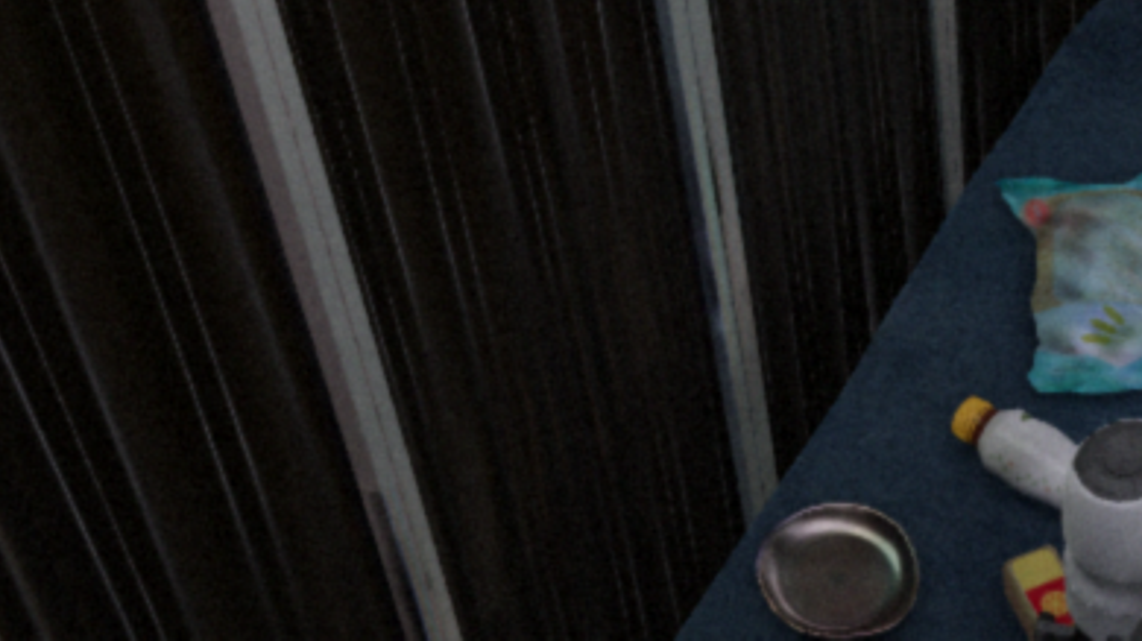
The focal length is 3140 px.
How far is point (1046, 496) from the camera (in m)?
2.65
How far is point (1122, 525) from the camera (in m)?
2.08
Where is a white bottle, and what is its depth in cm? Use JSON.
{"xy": [1026, 452], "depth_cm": 265.1}
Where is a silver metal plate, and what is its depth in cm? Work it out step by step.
Position in the image: (876, 586)
Edges: (755, 570), (918, 570)
Apparent size = 918 - 755 = 163 px
Physical size ≈ 13.8 cm
Depth = focal length * physical size / apparent size = 3140 * 13.8 / 163 = 265.8 cm
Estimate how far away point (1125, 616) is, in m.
2.16
